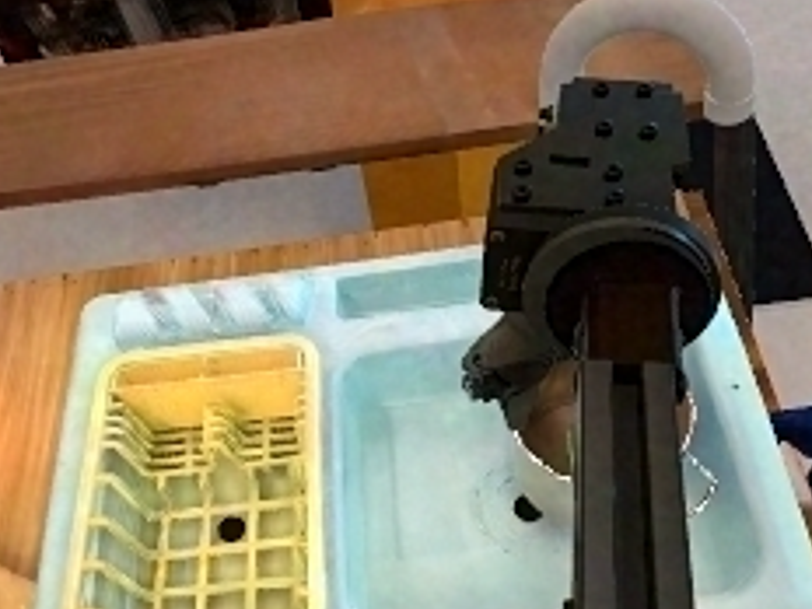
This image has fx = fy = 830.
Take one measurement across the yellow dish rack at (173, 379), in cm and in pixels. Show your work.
True size ≈ 13.3 cm
Edges: (77, 504), (325, 496)
Size in the image = √((325 - 77)² + (504 - 496)²) = 248 px
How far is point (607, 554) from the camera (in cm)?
15.2
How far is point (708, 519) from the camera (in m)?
0.460
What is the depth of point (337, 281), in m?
0.517
